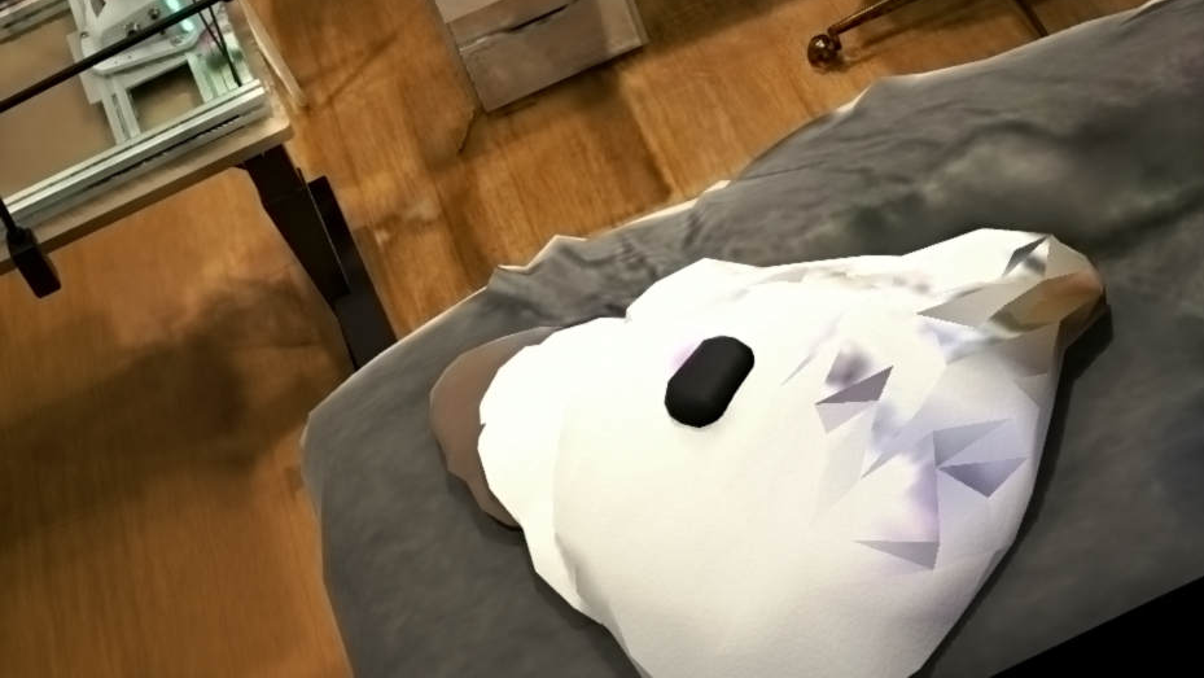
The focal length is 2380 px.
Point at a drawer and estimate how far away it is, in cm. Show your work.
Pixel: (529, 51)
Edges: (473, 79), (629, 11)
Apparent size = sqrt((629 - 473)^2 + (79 - 11)^2) = 170 px
Real size ≈ 32.2 cm
Depth = focal length * real size / apparent size = 2380 * 32.2 / 170 = 450.8 cm
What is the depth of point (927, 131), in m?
3.023
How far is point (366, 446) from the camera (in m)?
2.962
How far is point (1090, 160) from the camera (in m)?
2.932
